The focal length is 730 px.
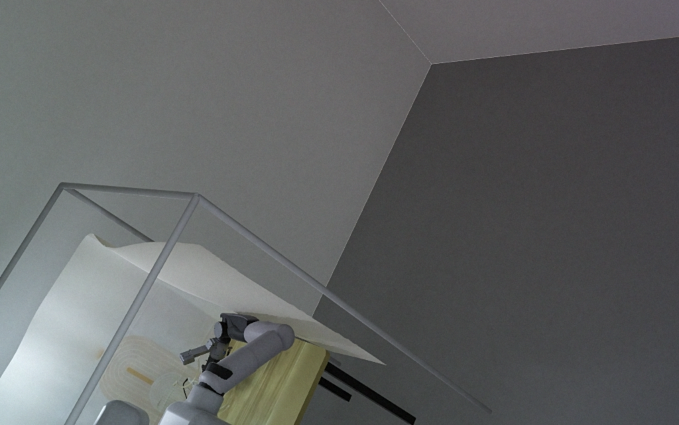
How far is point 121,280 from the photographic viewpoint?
2683 millimetres

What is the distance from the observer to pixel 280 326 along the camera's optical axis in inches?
93.88

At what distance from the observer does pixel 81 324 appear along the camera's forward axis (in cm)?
259.8

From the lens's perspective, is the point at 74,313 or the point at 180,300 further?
the point at 180,300

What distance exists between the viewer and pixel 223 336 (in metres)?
2.63

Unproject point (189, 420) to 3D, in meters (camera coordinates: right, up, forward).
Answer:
(-0.425, -0.586, 2.063)

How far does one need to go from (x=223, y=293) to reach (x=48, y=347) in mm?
635

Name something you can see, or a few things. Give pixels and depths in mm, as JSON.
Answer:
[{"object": "white booth curtain", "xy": [214, 278], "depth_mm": 2362}]

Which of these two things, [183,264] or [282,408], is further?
[282,408]

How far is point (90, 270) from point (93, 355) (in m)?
0.31

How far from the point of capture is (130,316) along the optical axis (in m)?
1.83

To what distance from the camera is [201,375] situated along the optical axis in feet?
7.13

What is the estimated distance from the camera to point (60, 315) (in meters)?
2.54

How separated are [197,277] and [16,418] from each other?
77.7cm

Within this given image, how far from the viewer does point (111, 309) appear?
8.767 ft

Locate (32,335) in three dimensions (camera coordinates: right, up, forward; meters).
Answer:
(-1.039, -0.414, 2.469)

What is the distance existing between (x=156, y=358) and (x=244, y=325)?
1.646 feet

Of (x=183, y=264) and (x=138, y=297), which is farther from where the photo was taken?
(x=183, y=264)
